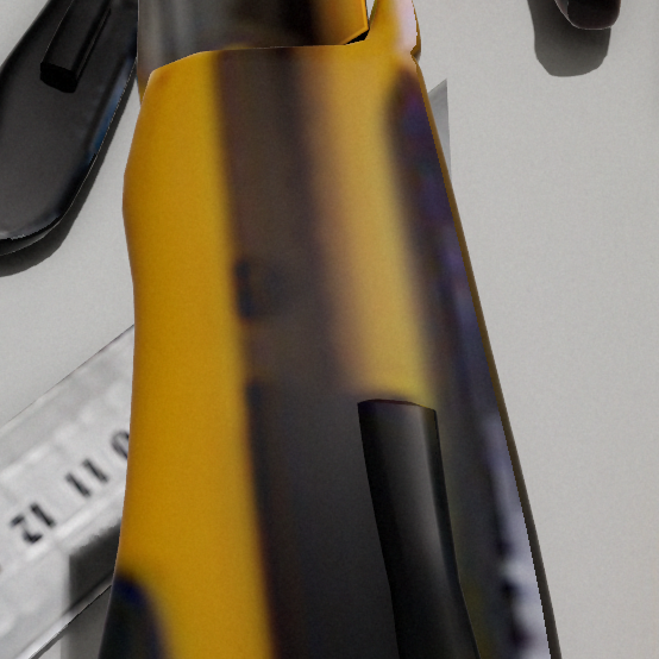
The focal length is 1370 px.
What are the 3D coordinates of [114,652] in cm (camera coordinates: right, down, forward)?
(-1.6, 2.4, 9.8)

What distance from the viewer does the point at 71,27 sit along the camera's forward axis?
22.2 centimetres

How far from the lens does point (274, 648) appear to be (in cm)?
9.8

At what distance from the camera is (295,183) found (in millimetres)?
116

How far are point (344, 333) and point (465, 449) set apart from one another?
13 millimetres

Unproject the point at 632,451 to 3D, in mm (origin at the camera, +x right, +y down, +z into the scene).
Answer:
(46, 19, 212)

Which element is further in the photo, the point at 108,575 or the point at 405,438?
the point at 108,575

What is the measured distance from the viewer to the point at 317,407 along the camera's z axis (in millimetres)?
107

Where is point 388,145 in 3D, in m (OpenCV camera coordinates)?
(0.005, -0.016, 0.119)

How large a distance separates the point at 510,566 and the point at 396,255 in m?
0.03

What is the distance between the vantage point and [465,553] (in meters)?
0.10

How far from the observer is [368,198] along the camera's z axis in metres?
0.12

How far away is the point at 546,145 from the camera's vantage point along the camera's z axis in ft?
0.79

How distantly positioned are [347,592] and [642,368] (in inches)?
5.14

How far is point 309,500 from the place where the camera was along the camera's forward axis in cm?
10.3

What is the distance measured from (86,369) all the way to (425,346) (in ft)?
0.33

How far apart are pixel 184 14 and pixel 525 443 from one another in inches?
3.99

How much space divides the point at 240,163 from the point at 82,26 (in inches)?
4.55

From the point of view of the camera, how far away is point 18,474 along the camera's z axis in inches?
7.49
